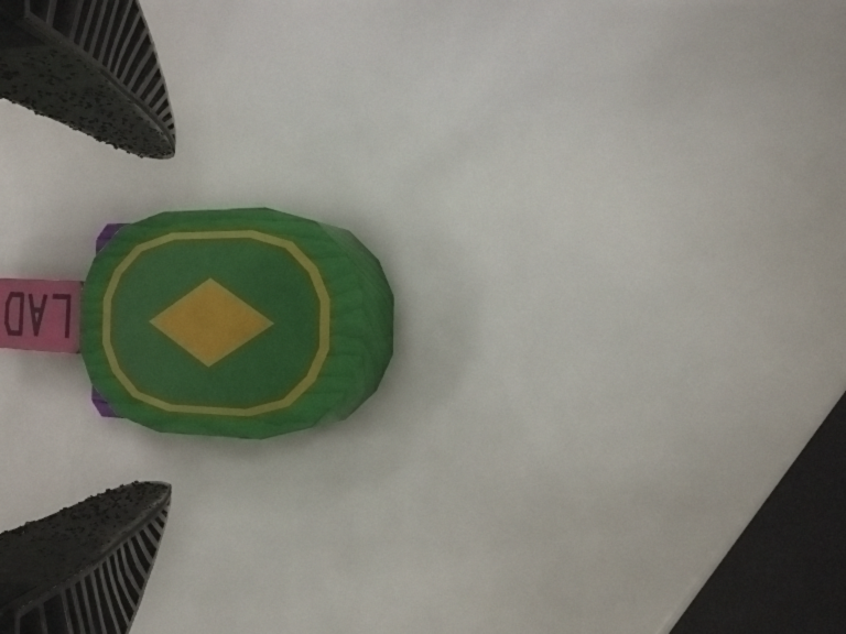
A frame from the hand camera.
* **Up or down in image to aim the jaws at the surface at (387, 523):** down
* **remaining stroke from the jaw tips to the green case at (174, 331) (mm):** 10
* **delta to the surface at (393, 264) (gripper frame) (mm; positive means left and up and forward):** (-53, +15, +20)
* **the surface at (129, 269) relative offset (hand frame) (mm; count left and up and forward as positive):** (+22, +14, +13)
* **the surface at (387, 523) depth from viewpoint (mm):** 214
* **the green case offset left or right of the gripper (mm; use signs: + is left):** +7
